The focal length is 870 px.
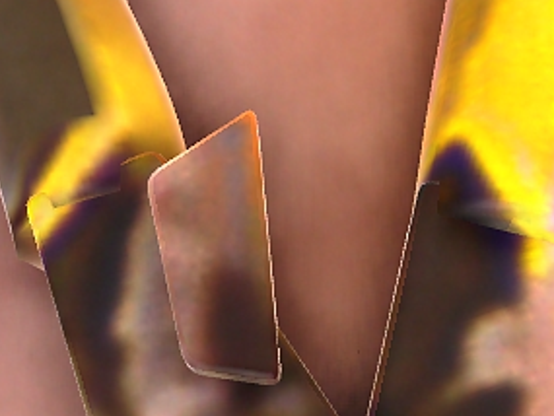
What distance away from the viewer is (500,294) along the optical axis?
11.2 centimetres

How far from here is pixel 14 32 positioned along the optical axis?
0.12 metres

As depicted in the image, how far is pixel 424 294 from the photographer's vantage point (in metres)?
0.11

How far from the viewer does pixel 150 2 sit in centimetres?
15.9

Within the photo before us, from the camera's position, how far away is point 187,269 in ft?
0.35

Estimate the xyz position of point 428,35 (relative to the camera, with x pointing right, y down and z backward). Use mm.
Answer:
(27, -30, -154)

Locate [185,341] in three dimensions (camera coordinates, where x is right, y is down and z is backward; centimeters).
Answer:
(-1.1, 1.6, -10.3)

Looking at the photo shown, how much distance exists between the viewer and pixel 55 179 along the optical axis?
11.6 centimetres

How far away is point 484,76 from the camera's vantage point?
0.12 m

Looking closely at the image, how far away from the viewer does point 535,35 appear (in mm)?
120

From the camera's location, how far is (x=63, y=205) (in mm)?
115
